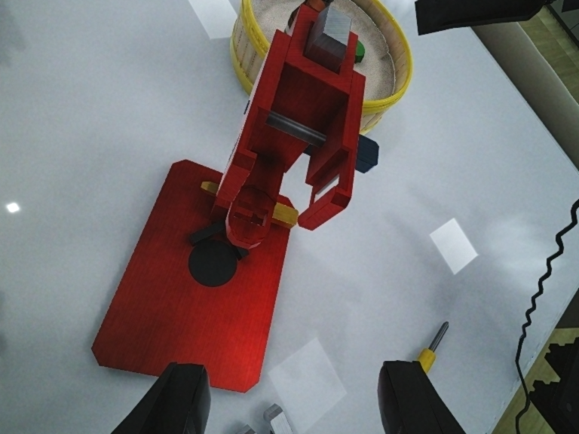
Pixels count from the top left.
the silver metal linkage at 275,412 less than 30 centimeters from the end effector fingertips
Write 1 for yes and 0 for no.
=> 1
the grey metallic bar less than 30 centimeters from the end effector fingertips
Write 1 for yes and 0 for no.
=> 1
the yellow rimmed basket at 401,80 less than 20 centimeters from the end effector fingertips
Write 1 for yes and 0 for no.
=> 0
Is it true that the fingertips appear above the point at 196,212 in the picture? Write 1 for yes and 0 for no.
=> 0
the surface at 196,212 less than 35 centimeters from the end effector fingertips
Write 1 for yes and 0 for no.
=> 1
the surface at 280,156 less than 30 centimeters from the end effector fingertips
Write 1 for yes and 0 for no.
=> 1
